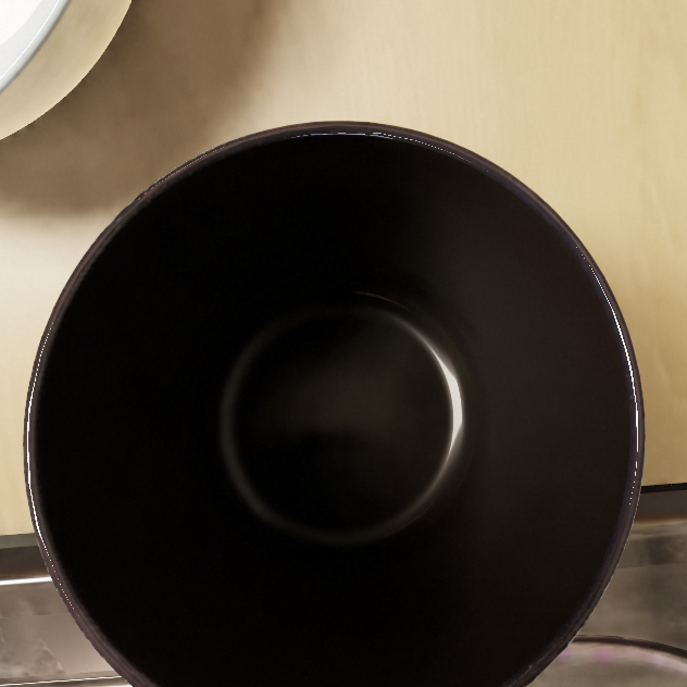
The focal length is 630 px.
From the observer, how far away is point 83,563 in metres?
0.09

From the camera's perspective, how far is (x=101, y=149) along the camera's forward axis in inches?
8.02

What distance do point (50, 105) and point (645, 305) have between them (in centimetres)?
18.7

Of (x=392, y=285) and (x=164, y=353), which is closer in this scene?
(x=164, y=353)

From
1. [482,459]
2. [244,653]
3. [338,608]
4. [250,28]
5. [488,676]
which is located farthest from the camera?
[250,28]

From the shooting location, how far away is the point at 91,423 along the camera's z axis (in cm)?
11.1

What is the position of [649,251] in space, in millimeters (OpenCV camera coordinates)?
(98, -29, 199)

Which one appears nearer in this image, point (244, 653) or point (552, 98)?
point (244, 653)

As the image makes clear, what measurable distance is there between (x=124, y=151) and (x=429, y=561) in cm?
15.5

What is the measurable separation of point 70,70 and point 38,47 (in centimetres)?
2.5

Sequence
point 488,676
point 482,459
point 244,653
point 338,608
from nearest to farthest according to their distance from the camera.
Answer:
point 488,676 → point 244,653 → point 338,608 → point 482,459

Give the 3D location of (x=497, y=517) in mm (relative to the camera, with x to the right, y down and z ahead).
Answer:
(36, 41, 146)

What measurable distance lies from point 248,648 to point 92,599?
0.04m

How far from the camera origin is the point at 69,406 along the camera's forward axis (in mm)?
98

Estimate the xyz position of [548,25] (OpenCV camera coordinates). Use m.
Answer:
(0.062, -0.096, 0.190)

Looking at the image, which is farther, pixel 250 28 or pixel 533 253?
pixel 250 28

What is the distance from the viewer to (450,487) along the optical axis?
0.592ft

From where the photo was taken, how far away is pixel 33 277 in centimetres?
21.2

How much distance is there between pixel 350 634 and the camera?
131 millimetres

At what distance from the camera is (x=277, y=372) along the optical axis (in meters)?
0.19

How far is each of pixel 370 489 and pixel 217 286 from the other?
0.07 m

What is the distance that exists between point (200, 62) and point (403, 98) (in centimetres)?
6.4

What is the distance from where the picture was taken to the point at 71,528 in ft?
0.30
